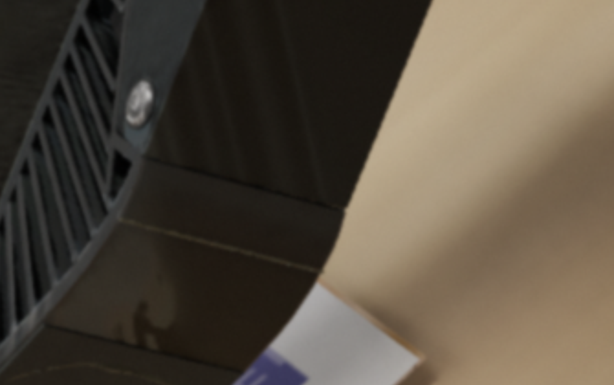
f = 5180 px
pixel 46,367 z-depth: 21.3 in
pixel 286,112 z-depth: 20.9 in
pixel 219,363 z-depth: 21.5 in
